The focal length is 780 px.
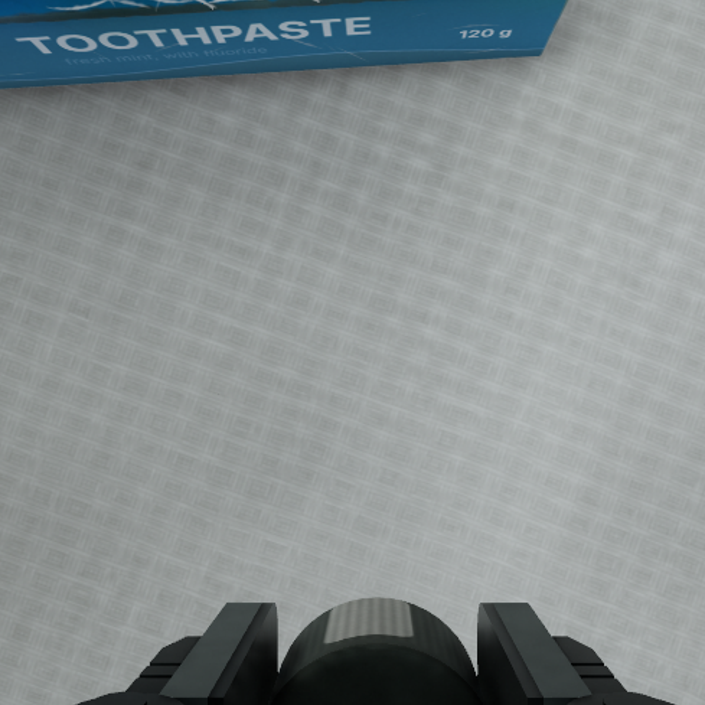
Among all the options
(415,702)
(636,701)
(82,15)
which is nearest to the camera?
(636,701)

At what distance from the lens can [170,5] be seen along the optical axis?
0.20 metres

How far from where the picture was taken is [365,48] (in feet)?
0.73

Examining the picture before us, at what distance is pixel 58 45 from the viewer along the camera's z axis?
212 mm

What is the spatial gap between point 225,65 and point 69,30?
1.72 inches

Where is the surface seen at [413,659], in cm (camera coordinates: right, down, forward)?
(0.7, 3.8, 9.5)

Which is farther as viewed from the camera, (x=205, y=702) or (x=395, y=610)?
(x=395, y=610)

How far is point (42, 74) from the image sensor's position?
230mm

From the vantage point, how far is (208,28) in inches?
8.11

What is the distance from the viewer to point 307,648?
104 mm

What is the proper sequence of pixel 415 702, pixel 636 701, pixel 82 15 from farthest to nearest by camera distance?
pixel 82 15, pixel 415 702, pixel 636 701

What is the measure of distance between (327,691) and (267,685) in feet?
0.04

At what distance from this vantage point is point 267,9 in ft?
0.65

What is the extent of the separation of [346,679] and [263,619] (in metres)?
0.01

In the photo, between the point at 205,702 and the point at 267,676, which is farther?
the point at 267,676

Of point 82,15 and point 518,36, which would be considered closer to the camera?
point 82,15

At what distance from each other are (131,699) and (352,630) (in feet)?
0.12

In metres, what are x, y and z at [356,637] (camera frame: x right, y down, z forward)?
(0.001, 0.036, 0.099)

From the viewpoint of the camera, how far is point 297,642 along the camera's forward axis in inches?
4.44

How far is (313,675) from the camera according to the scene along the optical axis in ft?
0.31

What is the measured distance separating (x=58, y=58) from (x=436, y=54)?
0.346 ft

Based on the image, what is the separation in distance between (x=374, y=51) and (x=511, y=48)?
0.04 m

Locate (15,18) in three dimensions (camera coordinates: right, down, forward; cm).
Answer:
(-8.3, -8.2, 19.8)
